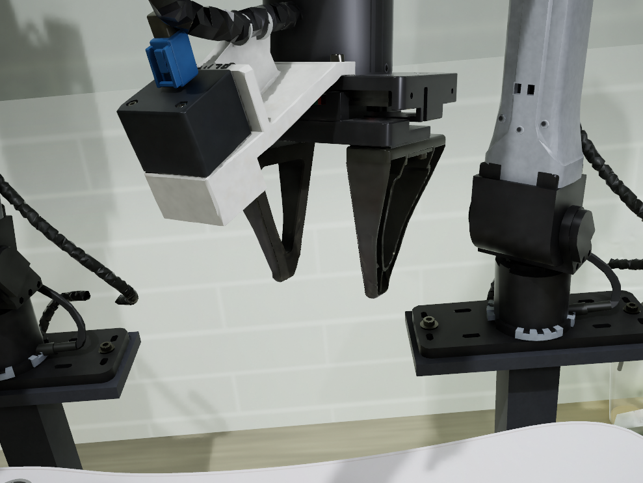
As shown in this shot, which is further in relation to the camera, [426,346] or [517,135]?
[426,346]

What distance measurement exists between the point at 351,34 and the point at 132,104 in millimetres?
99

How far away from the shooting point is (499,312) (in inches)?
23.70

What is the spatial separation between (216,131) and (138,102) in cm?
2.7

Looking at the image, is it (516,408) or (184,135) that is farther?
(516,408)

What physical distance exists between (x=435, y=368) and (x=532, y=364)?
3.17 inches

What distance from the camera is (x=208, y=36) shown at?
0.23 m

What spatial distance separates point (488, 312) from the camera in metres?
0.62

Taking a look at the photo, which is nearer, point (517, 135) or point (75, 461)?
point (517, 135)

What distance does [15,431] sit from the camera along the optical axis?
641 mm

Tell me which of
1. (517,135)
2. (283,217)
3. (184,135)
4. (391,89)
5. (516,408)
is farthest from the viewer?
(516,408)

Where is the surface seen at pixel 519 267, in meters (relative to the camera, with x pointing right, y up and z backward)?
(0.162, -0.021, -0.576)

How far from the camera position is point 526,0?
1.596 ft

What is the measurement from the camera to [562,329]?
58.4 centimetres

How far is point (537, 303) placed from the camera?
57.5 cm

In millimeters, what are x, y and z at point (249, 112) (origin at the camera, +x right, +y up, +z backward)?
(-25, 45, -245)

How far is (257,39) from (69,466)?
22.06 inches

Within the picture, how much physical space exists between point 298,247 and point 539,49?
0.817 ft

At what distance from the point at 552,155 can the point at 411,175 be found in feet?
0.71

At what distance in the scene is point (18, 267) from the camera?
568 millimetres

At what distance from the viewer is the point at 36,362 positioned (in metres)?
0.61

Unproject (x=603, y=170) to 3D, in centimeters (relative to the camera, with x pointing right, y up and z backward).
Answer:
(21.4, 5.4, -53.8)

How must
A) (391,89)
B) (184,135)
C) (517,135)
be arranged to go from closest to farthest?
(184,135), (391,89), (517,135)
